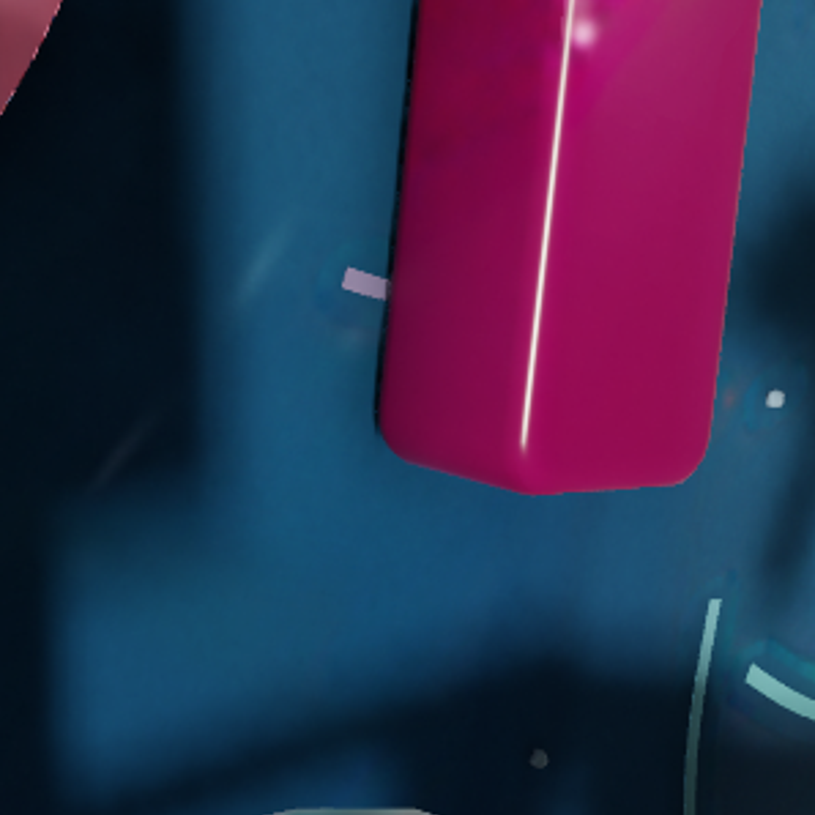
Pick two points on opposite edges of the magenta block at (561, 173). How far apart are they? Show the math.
True size ~ 5.0 cm
Opposite edges: (405, 158), (739, 191)
Apparent size = sqrt((739 - 405)**2 + (191 - 158)**2) = 336 px
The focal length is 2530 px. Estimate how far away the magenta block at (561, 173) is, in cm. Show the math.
Distance from the camera = focal length * true size / apparent size = 2530 * 5.0 / 336 = 37.6 cm
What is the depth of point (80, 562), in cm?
32.7
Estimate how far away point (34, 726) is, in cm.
32.6
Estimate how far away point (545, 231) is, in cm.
33.8
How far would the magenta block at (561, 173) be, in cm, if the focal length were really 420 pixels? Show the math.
Distance from the camera = focal length * true size / apparent size = 420 * 5.0 / 336 = 6.2 cm
